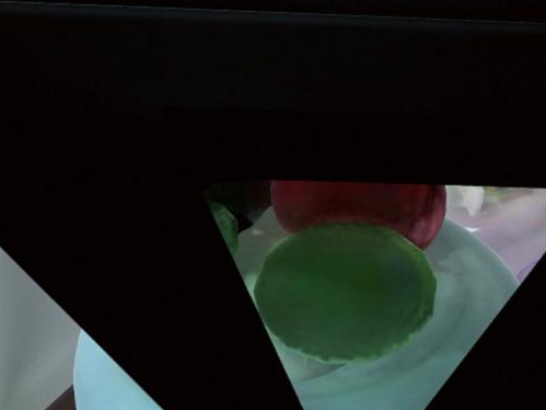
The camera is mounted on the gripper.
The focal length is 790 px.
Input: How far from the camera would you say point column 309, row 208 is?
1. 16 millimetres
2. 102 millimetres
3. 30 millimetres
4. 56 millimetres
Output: 2
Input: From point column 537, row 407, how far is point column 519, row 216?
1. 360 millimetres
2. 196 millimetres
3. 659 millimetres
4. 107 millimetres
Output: 2
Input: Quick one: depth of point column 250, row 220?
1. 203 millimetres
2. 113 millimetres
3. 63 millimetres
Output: 2
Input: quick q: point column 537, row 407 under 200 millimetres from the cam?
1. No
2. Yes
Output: 2
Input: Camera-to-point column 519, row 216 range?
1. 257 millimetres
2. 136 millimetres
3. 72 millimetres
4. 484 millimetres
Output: 1
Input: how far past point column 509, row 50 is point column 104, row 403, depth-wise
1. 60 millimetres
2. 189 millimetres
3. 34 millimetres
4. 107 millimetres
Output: 1
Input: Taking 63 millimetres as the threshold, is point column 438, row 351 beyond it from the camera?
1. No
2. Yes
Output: 2
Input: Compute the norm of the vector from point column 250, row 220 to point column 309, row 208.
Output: 14 millimetres
